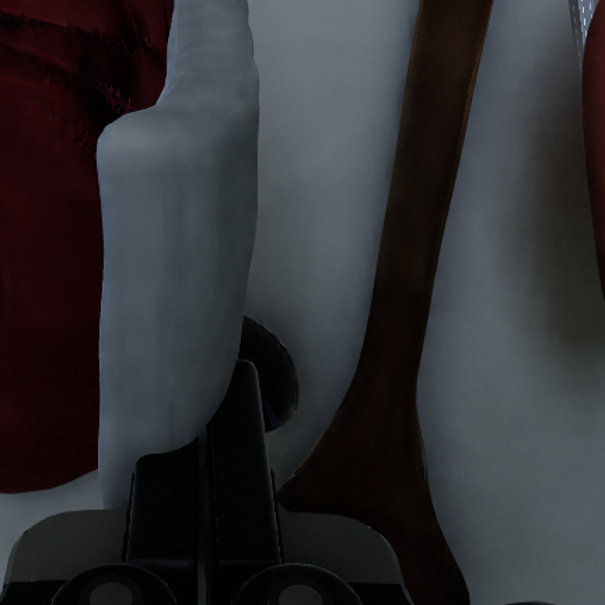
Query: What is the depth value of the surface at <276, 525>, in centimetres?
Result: 10 cm
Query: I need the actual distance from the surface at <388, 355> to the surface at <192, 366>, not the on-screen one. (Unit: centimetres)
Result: 15 cm
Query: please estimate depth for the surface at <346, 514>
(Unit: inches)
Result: 11 in
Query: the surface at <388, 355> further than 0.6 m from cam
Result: no
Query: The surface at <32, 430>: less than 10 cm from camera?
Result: no
